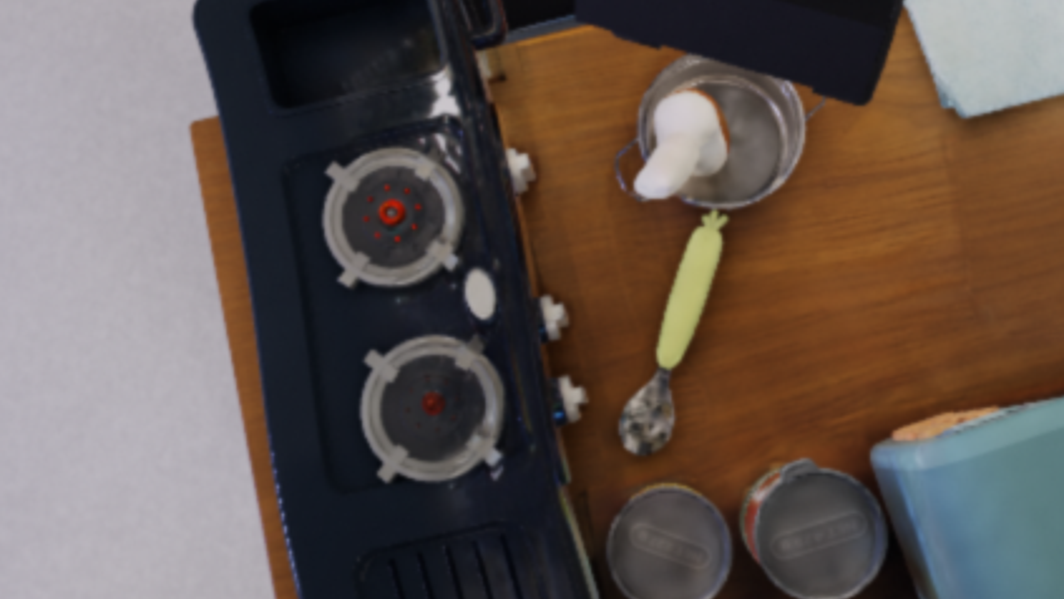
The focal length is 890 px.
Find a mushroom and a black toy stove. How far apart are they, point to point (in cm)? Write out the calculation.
Mushroom: pixel (687, 127), depth ≈ 51.7 cm
Black toy stove: pixel (403, 200), depth ≈ 51.9 cm
Difference in the image plane ≈ 17.0 cm
Depth difference = 51.9 - 51.7 = 0.2 cm
Total distance = sqrt(difference in the image plane^2 + depth difference^2) = sqrt(17.0^2 + 0.2^2) = 17.0 cm
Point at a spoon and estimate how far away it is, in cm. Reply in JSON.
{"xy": [642, 414], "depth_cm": 54.4}
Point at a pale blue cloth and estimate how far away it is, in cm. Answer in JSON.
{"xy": [982, 23], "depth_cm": 55.3}
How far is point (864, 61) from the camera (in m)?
0.252
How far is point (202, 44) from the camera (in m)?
0.539
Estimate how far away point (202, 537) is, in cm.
123.3
